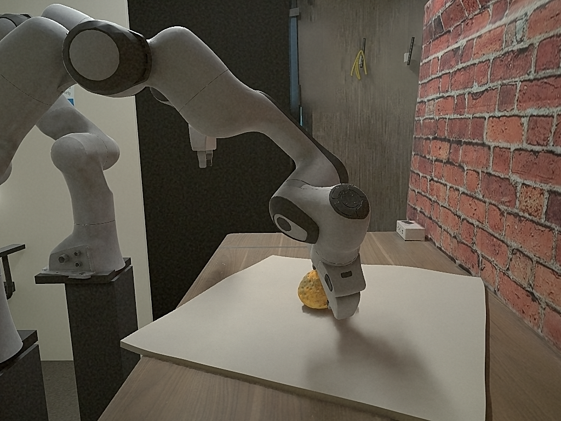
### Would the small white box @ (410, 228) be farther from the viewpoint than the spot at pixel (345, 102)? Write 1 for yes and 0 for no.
0

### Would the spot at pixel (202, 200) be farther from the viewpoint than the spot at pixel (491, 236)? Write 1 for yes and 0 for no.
1

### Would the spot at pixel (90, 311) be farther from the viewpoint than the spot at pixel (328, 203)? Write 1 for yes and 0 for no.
1

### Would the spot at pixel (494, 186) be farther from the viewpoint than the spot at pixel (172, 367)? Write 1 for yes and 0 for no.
1

